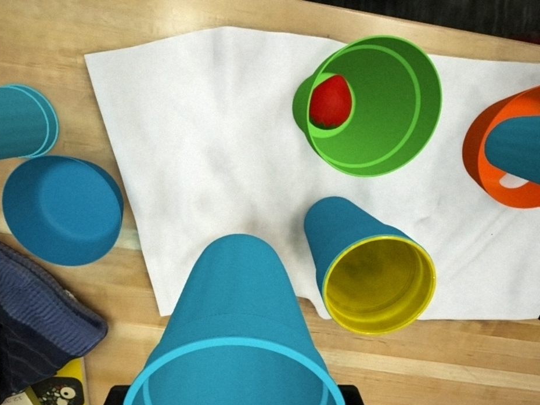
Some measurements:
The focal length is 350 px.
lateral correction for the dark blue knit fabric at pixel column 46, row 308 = left
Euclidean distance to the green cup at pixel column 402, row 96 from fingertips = 9.7 inches
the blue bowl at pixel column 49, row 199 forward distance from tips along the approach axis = 11.1 inches
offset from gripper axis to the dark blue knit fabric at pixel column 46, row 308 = left by 8.7 inches, down by 4.9 inches
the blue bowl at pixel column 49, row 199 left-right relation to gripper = left
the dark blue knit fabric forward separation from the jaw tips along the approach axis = 9.5 inches
